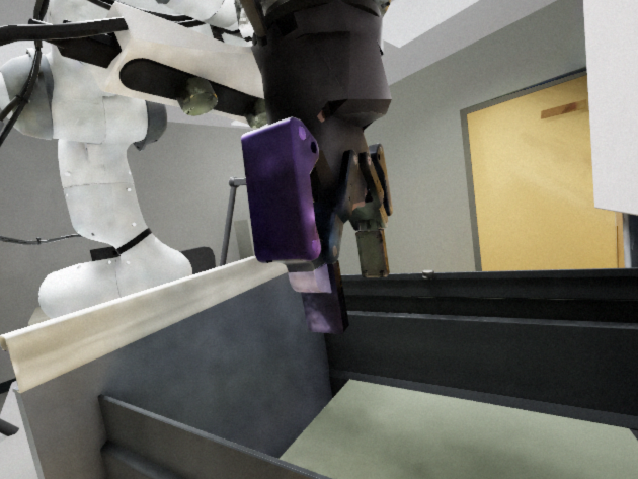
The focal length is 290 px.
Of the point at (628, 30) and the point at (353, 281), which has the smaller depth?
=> The point at (628, 30).
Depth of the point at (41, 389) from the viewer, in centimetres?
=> 17.2 centimetres.
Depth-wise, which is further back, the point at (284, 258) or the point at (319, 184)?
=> The point at (319, 184).
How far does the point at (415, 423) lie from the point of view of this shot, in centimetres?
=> 31.5 centimetres.
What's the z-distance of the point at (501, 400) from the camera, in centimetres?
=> 36.1 centimetres.
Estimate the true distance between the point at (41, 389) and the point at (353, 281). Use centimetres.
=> 34.4 centimetres.
